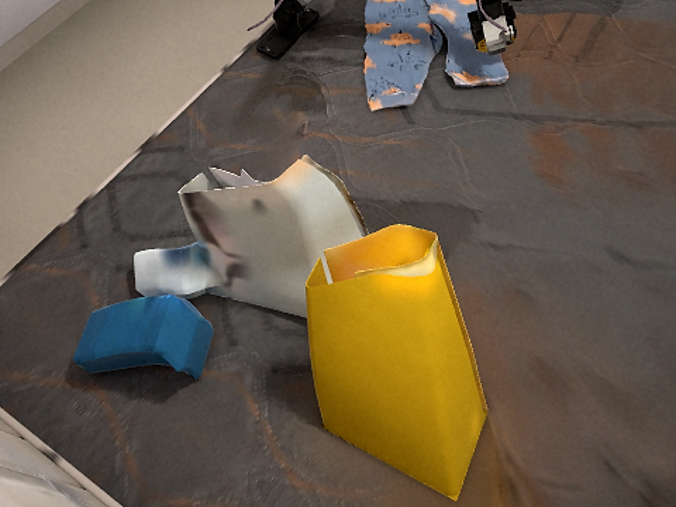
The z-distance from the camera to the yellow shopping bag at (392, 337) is 1.0 m.
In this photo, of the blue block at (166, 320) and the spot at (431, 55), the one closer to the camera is the blue block at (166, 320).
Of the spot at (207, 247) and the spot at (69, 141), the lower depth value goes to the spot at (207, 247).
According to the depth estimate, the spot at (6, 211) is 2.1 m from the camera.
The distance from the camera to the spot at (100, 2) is 2.6 m.
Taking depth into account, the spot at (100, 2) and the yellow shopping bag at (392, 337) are 2.3 m apart.
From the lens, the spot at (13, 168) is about 2.2 m away.
